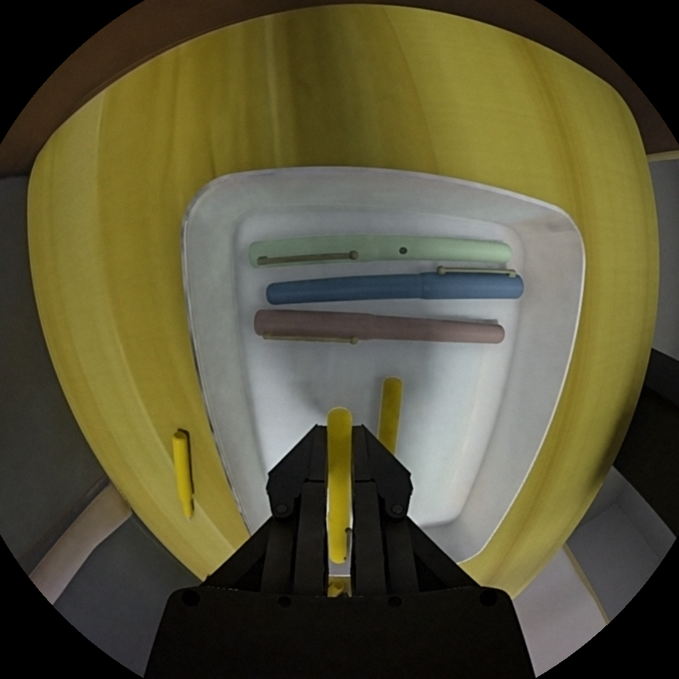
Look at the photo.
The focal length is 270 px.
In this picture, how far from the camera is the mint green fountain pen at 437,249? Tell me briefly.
12.1 centimeters, roughly.
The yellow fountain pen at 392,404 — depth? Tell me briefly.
Roughly 14.7 centimeters.
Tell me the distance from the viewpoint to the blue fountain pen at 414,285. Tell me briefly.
The blue fountain pen at 414,285 sits about 12.6 centimeters away.
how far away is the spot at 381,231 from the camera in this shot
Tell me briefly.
Approximately 13.1 centimeters.
